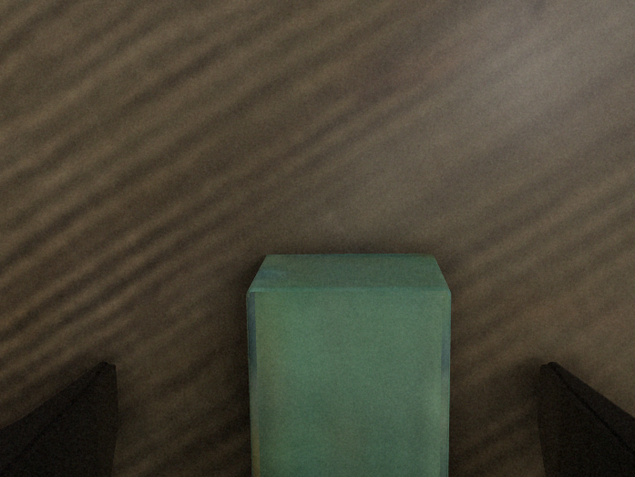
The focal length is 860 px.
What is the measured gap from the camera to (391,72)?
146 millimetres

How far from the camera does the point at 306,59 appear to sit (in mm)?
146

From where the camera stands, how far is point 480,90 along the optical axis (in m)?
0.15

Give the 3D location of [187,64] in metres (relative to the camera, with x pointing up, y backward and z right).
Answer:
(0.029, -0.147, -0.022)

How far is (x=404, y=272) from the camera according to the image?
0.438ft

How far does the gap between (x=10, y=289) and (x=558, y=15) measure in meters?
0.11

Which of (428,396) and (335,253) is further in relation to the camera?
(335,253)

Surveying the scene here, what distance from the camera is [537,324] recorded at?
0.15 m

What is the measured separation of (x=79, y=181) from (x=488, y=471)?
0.296 ft

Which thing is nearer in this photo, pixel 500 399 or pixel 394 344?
pixel 394 344

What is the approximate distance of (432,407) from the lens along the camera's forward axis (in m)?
0.12

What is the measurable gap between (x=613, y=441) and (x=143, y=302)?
0.272 ft

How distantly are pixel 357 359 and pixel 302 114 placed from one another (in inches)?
1.81

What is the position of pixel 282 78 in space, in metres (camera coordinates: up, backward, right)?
(0.027, -0.147, -0.006)

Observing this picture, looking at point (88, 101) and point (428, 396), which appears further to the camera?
point (88, 101)

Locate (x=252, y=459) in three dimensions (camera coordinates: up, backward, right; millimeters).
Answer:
(-33, -128, -10)

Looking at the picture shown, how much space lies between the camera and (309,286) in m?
0.12

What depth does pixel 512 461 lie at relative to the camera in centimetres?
15.6

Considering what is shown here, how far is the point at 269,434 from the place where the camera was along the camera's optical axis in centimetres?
12.7

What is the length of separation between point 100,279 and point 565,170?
83mm

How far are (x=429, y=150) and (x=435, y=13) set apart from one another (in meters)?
0.02
